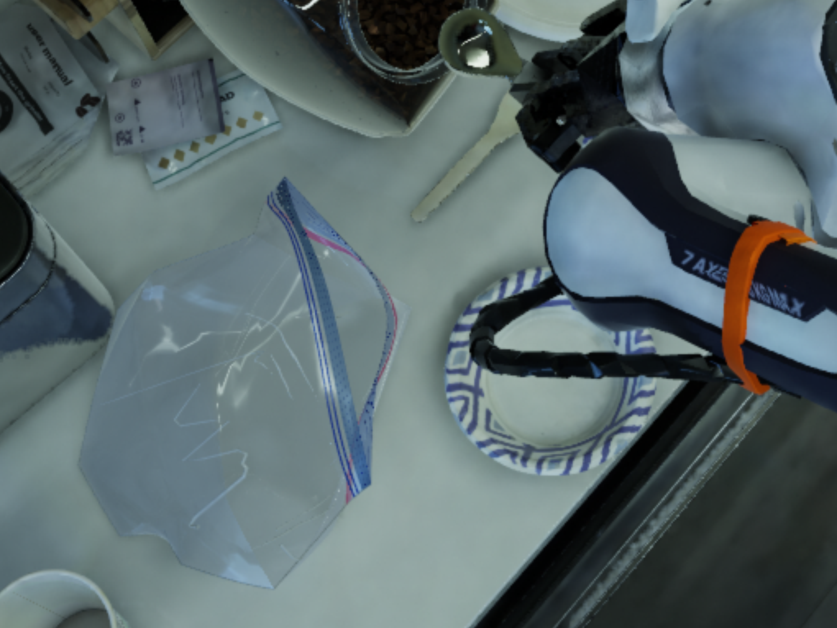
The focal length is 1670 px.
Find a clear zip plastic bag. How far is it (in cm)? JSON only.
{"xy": [189, 450], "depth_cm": 111.1}
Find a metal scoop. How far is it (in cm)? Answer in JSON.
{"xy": [470, 33], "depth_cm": 113.8}
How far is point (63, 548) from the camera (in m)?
1.16
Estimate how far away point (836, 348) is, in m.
0.69
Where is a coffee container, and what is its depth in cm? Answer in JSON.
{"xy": [329, 51], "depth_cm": 115.1}
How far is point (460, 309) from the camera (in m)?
1.24
